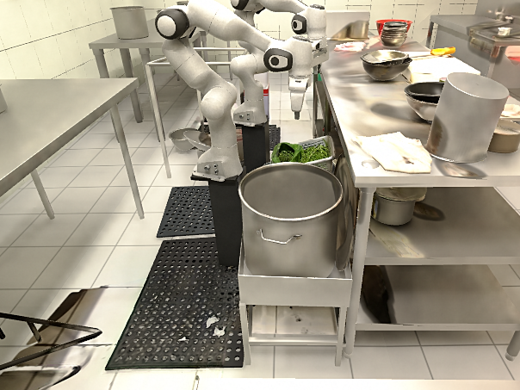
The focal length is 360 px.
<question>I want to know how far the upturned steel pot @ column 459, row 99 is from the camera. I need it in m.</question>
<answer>0.9 meters.</answer>
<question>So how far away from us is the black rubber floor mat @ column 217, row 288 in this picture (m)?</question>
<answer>1.7 meters.</answer>
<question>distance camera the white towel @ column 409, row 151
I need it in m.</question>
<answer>1.0 meters.</answer>
